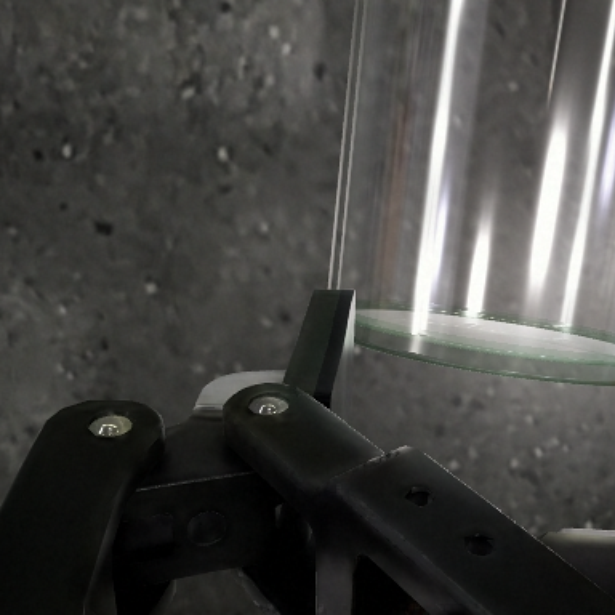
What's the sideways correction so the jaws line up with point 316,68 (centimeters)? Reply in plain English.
My estimate is 5.9 centimetres to the left.
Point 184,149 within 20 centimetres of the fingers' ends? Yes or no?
yes
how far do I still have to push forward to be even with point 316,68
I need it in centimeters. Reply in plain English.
8.0 centimetres in the pointing direction.
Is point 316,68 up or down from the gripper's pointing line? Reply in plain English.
Shift up.
